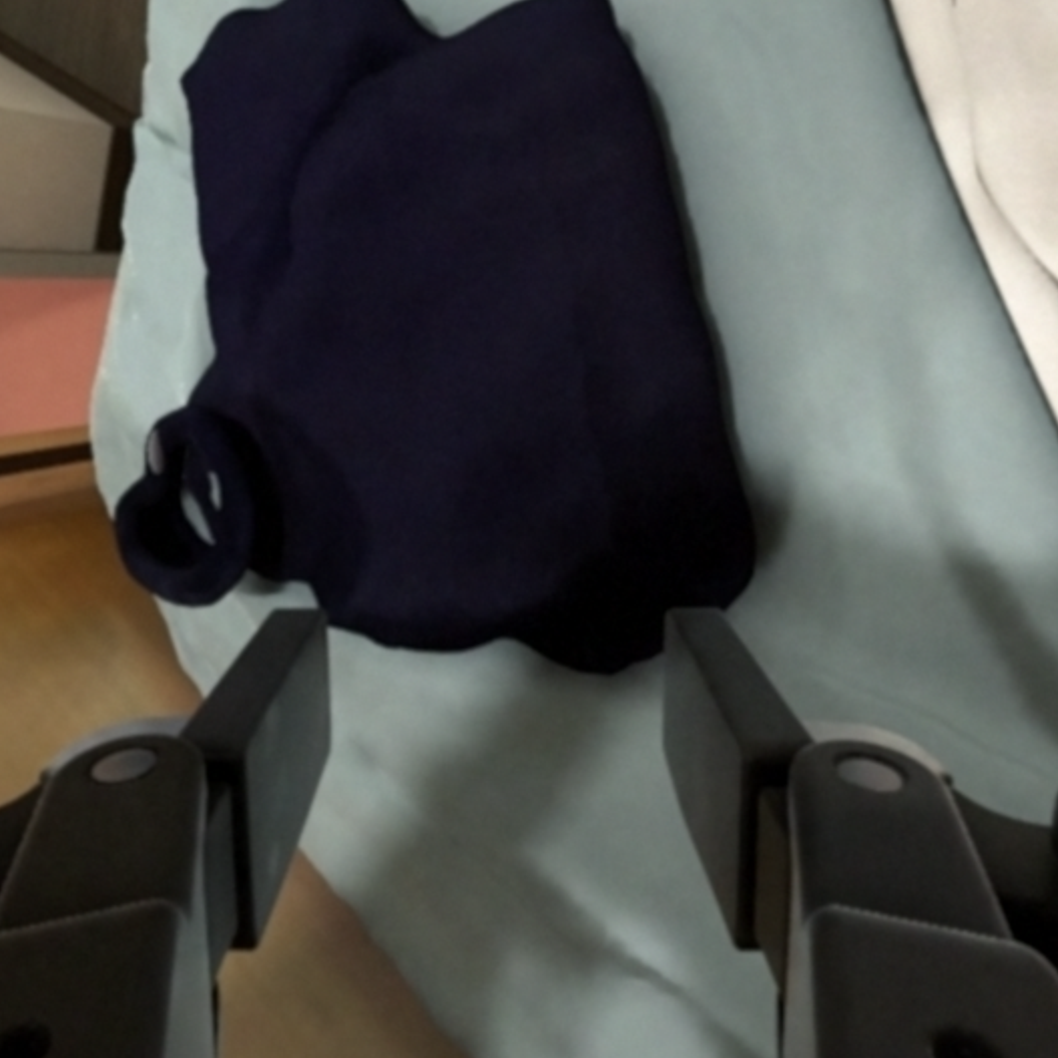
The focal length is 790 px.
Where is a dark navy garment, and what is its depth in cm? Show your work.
Pixel: (456, 374)
Opposite edges: (420, 652), (501, 6)
Apparent size = √((501 - 420)² + (652 - 6)²) = 651 px
Physical size ≈ 18.6 cm
Distance from the camera = focal length · physical size / apparent size = 790 · 18.6 / 651 = 22.6 cm
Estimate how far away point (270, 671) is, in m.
0.086
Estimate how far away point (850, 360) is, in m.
0.204
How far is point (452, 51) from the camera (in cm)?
22.0
